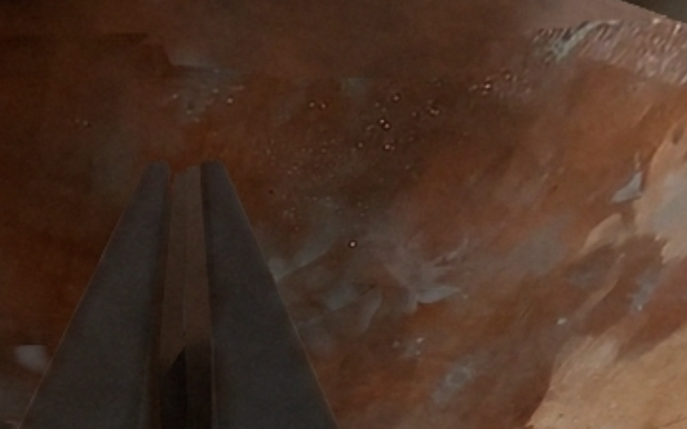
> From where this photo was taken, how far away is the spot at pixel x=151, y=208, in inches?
2.3 inches
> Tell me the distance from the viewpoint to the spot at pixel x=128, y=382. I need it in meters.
0.030 meters
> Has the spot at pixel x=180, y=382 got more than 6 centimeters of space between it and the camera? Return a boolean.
False
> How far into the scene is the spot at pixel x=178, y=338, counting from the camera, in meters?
0.038 meters
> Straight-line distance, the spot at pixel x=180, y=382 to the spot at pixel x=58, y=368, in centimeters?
1.0 centimeters
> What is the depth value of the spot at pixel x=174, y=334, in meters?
0.038 meters
